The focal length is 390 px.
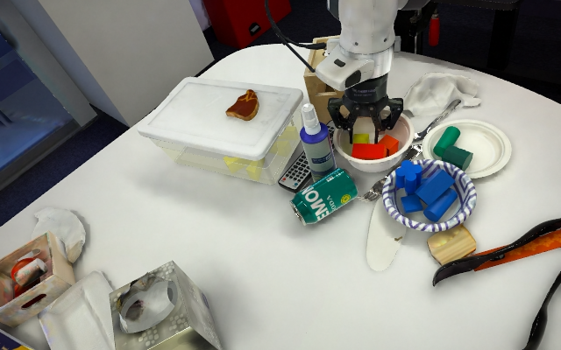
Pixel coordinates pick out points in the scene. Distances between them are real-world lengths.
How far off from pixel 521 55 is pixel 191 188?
190.5 cm

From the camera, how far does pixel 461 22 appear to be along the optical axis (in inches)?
89.20

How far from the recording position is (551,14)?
2.071m

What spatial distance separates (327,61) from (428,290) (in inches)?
15.54

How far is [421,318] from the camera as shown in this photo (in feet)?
1.864

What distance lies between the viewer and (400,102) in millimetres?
698

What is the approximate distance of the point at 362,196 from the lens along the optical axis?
720 millimetres

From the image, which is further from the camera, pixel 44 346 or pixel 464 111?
pixel 464 111

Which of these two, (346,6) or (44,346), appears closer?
(346,6)

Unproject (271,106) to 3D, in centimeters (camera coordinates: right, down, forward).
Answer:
(-1.9, -14.1, 78.8)

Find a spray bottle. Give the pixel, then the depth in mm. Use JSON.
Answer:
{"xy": [319, 157], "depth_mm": 696}

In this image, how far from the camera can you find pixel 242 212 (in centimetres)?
78.5

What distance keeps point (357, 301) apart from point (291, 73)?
664 millimetres

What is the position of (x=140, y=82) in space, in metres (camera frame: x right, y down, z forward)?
(-0.793, -0.525, 2.184)

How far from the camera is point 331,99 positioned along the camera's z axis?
0.731m

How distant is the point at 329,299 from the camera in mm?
621

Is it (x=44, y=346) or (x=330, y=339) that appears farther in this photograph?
(x=44, y=346)

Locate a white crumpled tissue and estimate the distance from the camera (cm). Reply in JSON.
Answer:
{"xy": [434, 99], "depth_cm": 82.9}

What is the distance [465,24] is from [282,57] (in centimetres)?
163.8
